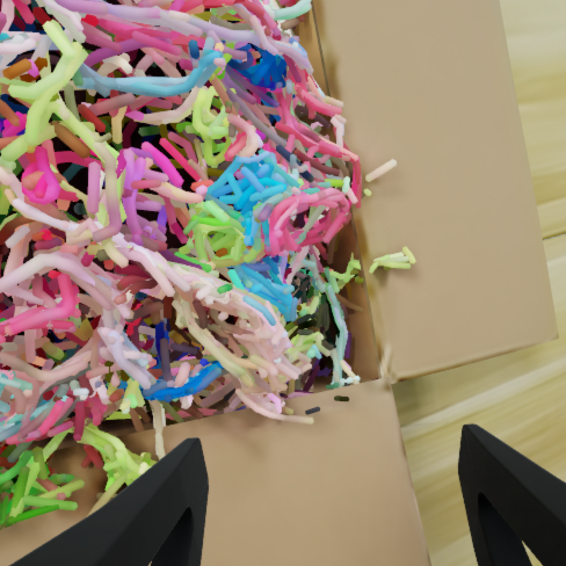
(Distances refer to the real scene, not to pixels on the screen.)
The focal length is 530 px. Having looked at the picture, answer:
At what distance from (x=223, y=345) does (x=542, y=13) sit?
29.30 inches

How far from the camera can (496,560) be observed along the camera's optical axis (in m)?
0.091

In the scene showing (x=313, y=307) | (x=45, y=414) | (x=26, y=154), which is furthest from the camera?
(x=313, y=307)

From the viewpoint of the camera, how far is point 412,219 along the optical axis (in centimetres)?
43.7

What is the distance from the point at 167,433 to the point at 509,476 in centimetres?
29.1

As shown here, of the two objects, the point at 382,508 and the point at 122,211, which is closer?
the point at 122,211

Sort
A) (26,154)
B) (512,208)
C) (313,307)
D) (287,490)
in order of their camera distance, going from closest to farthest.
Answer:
(26,154)
(287,490)
(313,307)
(512,208)

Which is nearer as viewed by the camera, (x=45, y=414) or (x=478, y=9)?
(x=45, y=414)

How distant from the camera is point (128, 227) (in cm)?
26.4

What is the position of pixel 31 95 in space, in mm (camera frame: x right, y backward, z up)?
(-103, -240, 76)

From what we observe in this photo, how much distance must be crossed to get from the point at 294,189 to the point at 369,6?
253mm

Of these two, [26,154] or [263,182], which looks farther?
[263,182]

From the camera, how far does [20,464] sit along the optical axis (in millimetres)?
293

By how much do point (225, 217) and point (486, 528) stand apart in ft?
0.765

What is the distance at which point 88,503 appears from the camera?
32.0cm

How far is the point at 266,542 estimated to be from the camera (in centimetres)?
34.3

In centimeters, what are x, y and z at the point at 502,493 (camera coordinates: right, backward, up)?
(3.8, -8.5, -3.6)

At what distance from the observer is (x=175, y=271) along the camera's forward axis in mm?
270

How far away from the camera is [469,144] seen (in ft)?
1.586

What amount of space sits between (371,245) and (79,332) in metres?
0.222

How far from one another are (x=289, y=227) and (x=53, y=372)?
181mm

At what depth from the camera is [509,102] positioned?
20.34 inches

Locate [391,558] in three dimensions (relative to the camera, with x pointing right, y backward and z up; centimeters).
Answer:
(7.9, -36.2, -20.0)
